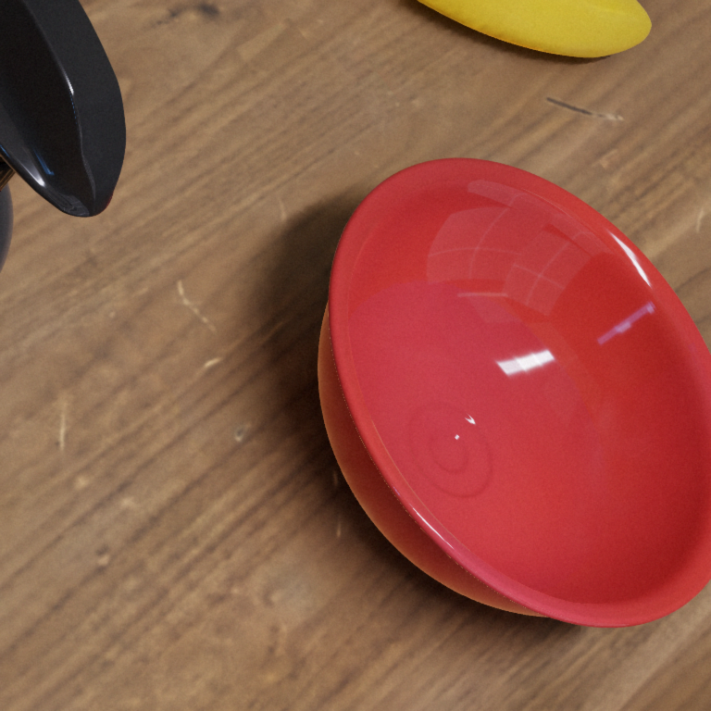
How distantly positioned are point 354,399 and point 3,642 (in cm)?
12.3

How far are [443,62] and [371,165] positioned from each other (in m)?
0.07

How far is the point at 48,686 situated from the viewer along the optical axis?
0.69 m

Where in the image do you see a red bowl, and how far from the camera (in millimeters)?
(502, 463), 822 millimeters

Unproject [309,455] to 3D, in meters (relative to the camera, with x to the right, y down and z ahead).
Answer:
(-0.014, 0.031, 0.782)

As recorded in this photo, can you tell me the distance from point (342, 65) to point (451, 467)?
15.6cm

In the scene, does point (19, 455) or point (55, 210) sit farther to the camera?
point (55, 210)

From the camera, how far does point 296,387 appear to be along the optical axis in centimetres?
79.2

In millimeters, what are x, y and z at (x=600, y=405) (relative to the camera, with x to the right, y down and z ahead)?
(82, 17, 839)

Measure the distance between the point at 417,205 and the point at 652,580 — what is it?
139mm

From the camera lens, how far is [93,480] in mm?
729

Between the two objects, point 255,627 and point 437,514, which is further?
point 437,514

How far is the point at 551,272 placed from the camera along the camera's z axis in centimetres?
83.6

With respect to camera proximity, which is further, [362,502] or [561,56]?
[561,56]

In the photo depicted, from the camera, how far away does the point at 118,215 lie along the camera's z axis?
0.78m

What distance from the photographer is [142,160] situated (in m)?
0.80

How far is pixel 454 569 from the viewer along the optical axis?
2.422 feet

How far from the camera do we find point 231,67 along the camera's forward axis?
84.1 cm
